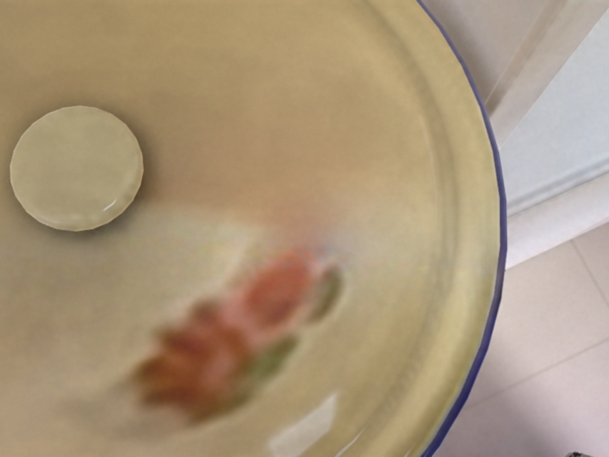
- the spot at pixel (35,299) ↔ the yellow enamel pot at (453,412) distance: 0.12 m.
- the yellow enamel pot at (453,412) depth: 0.17 m.
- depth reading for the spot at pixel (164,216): 0.17 m.
